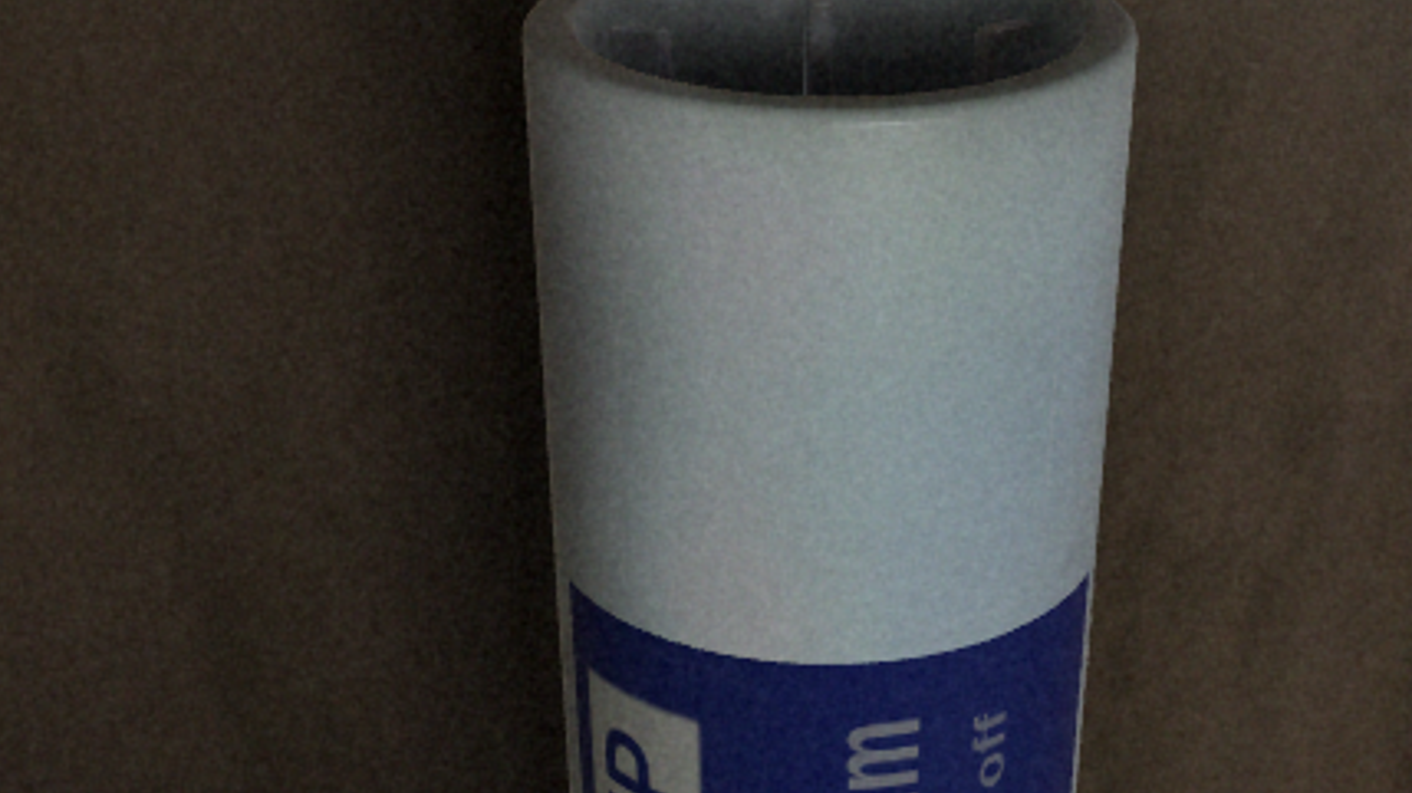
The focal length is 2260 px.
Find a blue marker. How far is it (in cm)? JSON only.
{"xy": [834, 386], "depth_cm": 6.1}
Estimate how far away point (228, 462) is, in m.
0.12
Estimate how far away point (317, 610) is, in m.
0.12
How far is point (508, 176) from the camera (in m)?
0.11
